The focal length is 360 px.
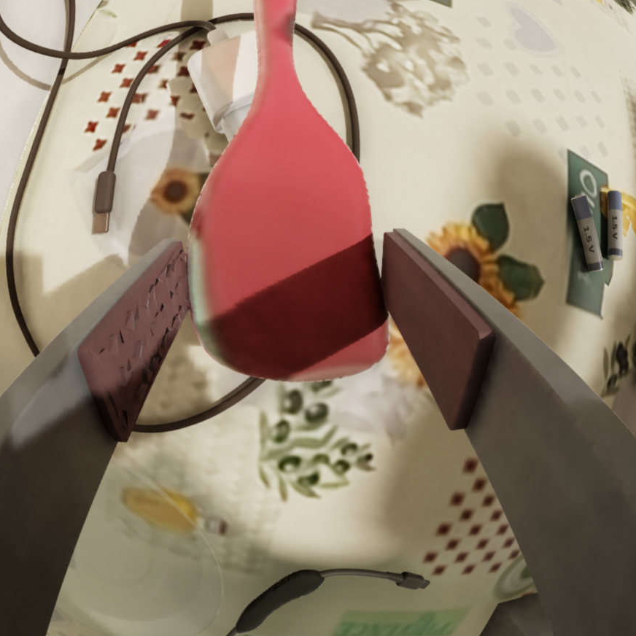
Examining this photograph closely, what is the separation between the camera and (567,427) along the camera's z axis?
0.100ft

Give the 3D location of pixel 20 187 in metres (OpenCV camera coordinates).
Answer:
(-0.150, -0.065, 0.126)

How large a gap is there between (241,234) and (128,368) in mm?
50

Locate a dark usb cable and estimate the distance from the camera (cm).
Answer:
(310, 583), 13.6 cm

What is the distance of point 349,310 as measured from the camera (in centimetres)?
9.5

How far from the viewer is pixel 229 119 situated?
0.13m

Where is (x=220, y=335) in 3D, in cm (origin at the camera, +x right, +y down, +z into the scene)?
(-2.6, 0.5, 9.2)

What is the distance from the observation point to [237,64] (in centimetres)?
12.2

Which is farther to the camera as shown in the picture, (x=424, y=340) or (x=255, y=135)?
(x=255, y=135)

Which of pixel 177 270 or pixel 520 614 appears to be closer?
pixel 177 270

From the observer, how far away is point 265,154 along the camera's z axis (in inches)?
3.58

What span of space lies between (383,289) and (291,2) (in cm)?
10.6

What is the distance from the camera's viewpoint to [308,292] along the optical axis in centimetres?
9.4

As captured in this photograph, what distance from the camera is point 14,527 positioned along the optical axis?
23 mm

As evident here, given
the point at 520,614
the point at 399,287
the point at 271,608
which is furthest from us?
the point at 520,614

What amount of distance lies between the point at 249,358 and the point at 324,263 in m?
0.03

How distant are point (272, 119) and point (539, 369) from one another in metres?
0.09

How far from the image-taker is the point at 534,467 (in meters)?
0.04

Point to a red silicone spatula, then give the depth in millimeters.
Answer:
(308, 253), 93 millimeters

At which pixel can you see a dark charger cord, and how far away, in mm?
(104, 190), 134 mm
